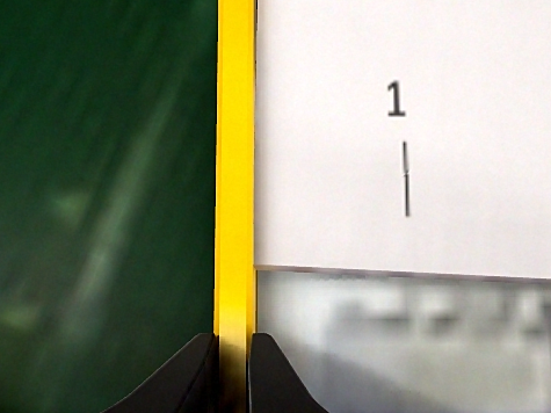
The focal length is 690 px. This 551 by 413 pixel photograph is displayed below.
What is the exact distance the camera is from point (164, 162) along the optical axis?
0.562ft

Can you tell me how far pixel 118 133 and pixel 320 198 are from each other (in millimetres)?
71

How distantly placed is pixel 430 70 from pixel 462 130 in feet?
0.042

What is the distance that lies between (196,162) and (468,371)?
0.082 m

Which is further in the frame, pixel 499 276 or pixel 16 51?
pixel 16 51

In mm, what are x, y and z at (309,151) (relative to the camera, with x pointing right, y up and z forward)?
(6, 10, 125)

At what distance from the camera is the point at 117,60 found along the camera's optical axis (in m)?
0.177

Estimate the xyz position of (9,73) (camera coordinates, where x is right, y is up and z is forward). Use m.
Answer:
(-0.068, 0.034, 0.176)

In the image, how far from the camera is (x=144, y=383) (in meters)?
0.087

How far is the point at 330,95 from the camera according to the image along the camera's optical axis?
127 mm

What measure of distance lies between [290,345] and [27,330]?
72 mm

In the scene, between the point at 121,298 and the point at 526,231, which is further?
the point at 121,298

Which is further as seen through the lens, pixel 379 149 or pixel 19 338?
pixel 19 338

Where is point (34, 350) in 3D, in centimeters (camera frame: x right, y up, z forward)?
(-5.7, -3.4, 16.3)

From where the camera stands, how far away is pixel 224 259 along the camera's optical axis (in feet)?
0.384

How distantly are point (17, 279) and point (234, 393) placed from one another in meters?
0.078

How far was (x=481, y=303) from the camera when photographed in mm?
129

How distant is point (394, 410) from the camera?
0.125 m

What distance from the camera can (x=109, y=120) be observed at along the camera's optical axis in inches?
6.83

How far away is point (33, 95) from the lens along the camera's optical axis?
0.574 ft

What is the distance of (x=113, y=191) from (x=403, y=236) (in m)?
0.080
